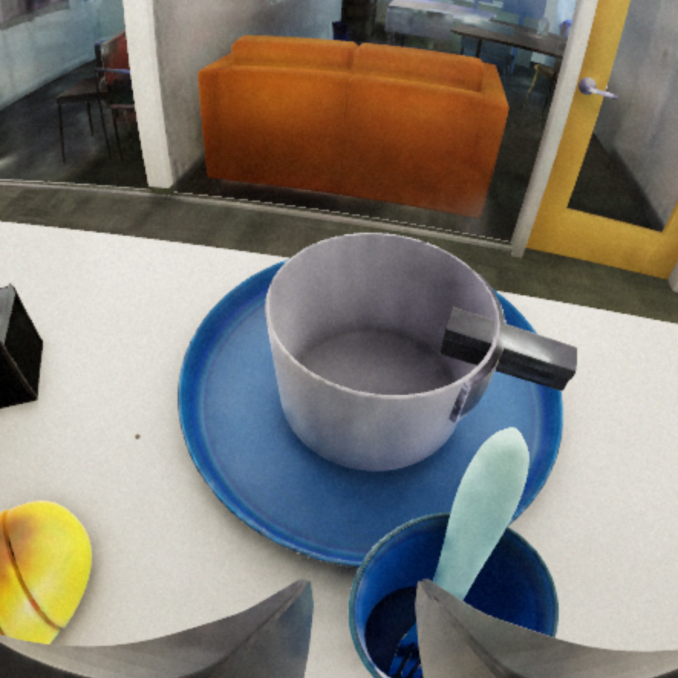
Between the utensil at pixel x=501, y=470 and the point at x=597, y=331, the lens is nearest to the utensil at pixel x=501, y=470.
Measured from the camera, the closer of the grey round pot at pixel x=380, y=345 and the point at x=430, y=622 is the point at x=430, y=622.
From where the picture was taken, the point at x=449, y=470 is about 26.1 centimetres away.
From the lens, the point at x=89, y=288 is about 36.0 centimetres away.
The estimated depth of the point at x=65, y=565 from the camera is 19.2 centimetres.
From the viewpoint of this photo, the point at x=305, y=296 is 28.6 centimetres away.
